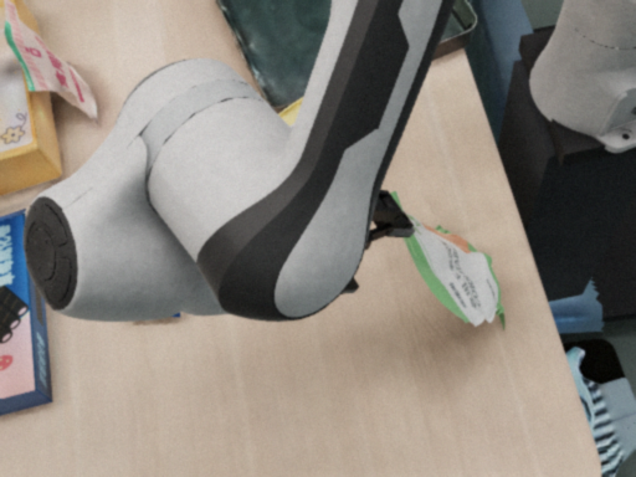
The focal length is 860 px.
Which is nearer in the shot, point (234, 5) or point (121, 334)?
point (121, 334)

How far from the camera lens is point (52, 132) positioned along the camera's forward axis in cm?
105.2

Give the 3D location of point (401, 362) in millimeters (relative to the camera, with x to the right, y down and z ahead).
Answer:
(88, 130, 910)

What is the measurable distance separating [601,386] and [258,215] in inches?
46.70

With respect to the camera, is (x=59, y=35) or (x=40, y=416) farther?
(x=59, y=35)

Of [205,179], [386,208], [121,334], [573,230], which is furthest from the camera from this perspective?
[573,230]

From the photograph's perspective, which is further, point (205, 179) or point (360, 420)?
point (360, 420)

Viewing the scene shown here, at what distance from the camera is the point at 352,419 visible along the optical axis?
0.889 m

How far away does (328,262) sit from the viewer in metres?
0.467

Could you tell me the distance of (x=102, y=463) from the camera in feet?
2.926

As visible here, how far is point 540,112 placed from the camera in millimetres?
1026

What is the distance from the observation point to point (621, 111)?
0.941m

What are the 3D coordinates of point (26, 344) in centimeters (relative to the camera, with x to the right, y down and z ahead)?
(-30.6, 11.2, 90.9)

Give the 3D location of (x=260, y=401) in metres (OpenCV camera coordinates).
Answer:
(-0.060, 0.171, 0.905)

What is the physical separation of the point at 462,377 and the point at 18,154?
1.804 ft

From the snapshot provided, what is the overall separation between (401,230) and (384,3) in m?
0.353

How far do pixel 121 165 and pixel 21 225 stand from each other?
1.691ft

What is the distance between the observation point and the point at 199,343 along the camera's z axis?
93.8 cm

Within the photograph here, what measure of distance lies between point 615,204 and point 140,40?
2.175 feet

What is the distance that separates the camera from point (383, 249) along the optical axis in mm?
967

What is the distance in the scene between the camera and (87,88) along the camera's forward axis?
1077mm

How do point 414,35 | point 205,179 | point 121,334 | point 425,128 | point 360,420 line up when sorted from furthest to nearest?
point 425,128
point 121,334
point 360,420
point 205,179
point 414,35

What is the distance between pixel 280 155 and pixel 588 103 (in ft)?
1.890
